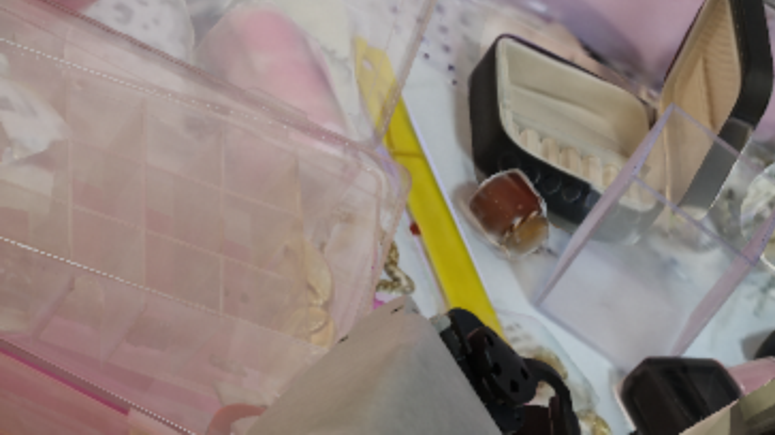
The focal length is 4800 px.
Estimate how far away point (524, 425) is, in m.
2.175
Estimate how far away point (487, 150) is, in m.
2.475
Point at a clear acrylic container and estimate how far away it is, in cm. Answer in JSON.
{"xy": [630, 271], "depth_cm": 240.9}
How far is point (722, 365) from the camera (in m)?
2.435
